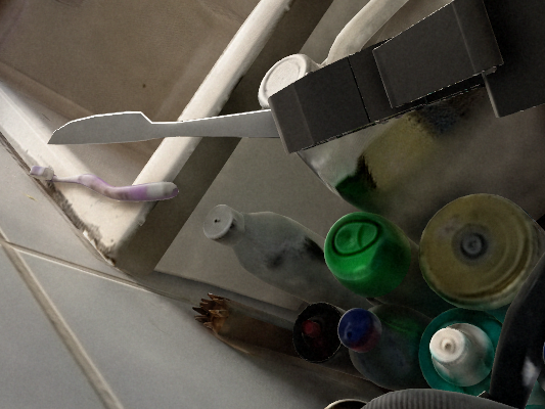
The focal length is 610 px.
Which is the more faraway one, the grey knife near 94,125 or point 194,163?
Point 194,163 is further.
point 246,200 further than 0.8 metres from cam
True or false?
False
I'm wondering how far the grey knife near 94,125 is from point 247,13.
Roughly 0.529 metres in a straight line.
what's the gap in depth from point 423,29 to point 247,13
Around 0.656 metres, I think.
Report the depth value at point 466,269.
Close to 0.431 metres.
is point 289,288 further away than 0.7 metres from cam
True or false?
False
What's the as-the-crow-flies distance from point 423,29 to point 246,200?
Roughly 0.361 metres.
